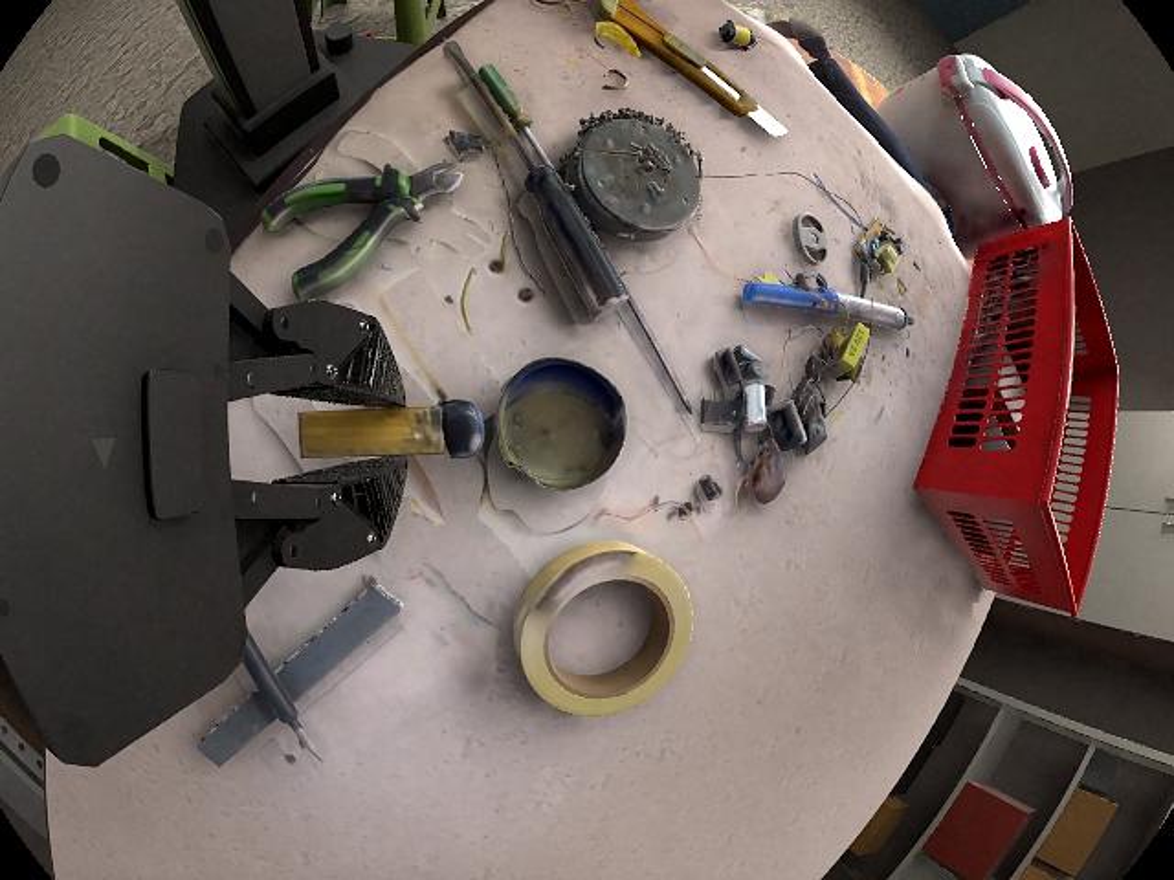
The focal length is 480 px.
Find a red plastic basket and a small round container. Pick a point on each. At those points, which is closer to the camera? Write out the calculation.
Red plastic basket: at (974, 492), depth ≈ 27.6 cm
Small round container: at (534, 424), depth ≈ 23.5 cm
Comparison: 23.5 < 27.6
Closer: small round container
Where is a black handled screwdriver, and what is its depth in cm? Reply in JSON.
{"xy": [551, 204], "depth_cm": 22.1}
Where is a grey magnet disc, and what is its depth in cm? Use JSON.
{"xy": [615, 171], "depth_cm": 22.7}
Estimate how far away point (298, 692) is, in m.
0.19
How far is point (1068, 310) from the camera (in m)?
0.24
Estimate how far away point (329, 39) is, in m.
0.55
